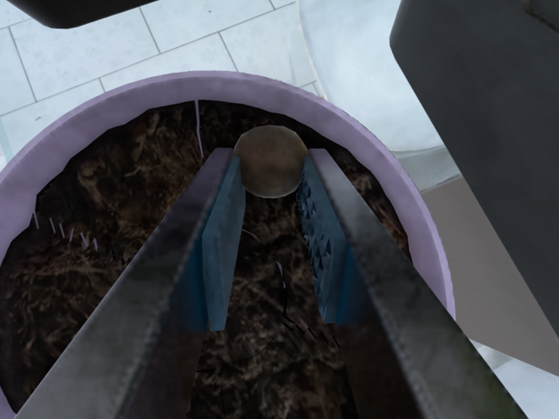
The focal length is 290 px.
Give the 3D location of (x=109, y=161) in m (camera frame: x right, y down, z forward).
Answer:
(-0.065, -0.018, 0.111)

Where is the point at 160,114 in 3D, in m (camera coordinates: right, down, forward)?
(-0.047, -0.037, 0.113)

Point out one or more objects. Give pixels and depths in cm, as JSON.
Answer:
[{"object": "clay pebble", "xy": [274, 150], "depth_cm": 7.9}, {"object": "dark brown soil", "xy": [126, 183], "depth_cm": 11.2}]

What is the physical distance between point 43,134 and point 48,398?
101mm

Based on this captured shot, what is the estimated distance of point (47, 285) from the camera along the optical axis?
100 mm

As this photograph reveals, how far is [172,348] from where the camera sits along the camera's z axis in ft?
0.109

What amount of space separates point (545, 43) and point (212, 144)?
118 millimetres

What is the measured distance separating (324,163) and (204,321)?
0.160 ft

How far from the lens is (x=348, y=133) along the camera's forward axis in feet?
0.344

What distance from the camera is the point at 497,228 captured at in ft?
0.527

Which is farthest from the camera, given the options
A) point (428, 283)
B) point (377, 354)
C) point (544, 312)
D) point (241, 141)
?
point (544, 312)

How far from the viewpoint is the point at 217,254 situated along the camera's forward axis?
4.5cm

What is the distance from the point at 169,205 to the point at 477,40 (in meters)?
0.140

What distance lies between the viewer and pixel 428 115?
0.176 m

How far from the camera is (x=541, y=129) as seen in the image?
10.8 cm

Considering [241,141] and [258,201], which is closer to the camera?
[241,141]

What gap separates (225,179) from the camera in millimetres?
65

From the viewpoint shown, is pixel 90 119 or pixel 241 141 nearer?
pixel 241 141
